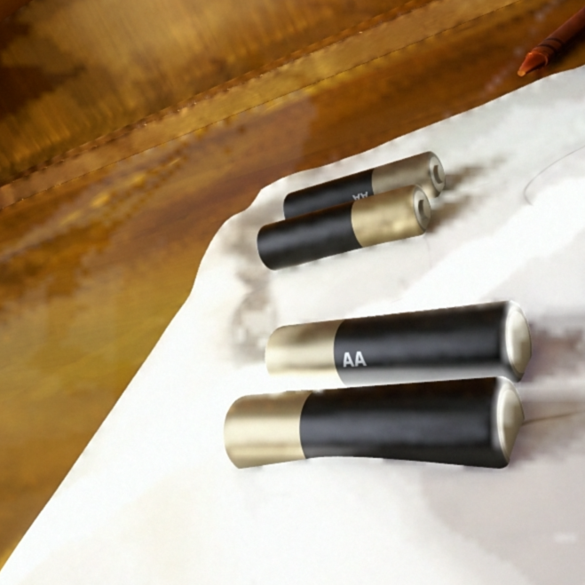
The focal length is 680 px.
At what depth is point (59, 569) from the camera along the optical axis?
0.121 metres

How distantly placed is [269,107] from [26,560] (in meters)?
0.377

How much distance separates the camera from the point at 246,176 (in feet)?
1.070

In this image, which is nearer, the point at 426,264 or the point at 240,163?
the point at 426,264

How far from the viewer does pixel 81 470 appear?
0.152 metres

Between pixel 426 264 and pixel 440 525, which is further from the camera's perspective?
pixel 426 264

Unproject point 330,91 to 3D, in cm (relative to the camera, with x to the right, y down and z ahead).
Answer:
(2.3, -12.1, 41.2)

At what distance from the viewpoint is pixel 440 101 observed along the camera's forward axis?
0.286 metres

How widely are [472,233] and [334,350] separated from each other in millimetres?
57

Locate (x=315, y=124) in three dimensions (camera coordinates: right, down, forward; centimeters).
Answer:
(1.2, -8.7, 35.4)

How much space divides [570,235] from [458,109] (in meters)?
0.135

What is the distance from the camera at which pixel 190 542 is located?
0.111 metres

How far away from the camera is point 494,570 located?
7.8 cm

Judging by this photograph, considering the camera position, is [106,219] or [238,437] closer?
[238,437]

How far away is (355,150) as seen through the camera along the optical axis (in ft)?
0.920

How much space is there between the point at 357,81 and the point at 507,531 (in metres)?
0.355

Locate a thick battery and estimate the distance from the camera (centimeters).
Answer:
[482,438], 9.1 centimeters

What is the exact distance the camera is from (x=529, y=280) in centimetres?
13.8
